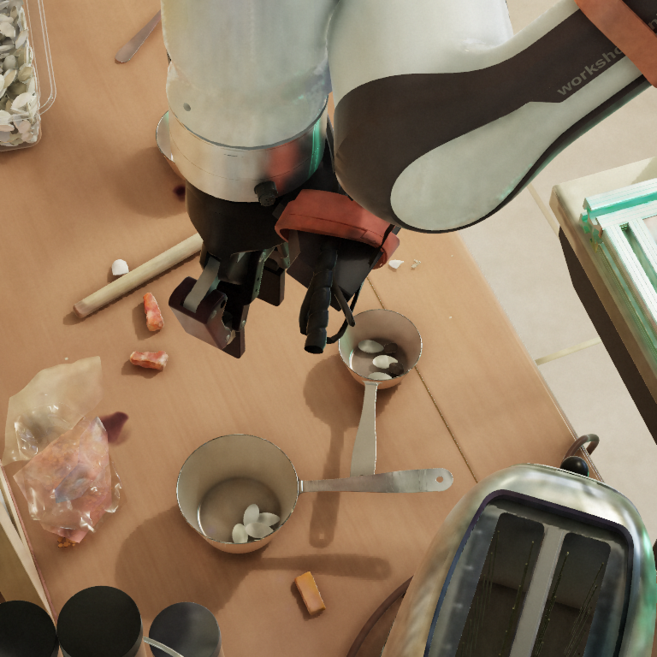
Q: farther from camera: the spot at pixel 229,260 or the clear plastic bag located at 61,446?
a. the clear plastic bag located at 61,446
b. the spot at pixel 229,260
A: a. the clear plastic bag located at 61,446
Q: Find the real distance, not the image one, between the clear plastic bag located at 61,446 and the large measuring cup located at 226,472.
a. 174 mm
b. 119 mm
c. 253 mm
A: b. 119 mm
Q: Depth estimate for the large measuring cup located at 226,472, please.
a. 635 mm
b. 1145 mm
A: b. 1145 mm
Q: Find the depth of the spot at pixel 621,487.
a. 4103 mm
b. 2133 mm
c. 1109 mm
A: b. 2133 mm
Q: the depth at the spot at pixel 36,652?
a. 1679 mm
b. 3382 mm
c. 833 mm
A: c. 833 mm
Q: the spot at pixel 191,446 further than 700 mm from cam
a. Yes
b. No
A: a. Yes
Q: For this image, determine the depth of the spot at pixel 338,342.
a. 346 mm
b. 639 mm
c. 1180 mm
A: c. 1180 mm
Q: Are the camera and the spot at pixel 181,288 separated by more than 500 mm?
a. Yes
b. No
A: a. Yes
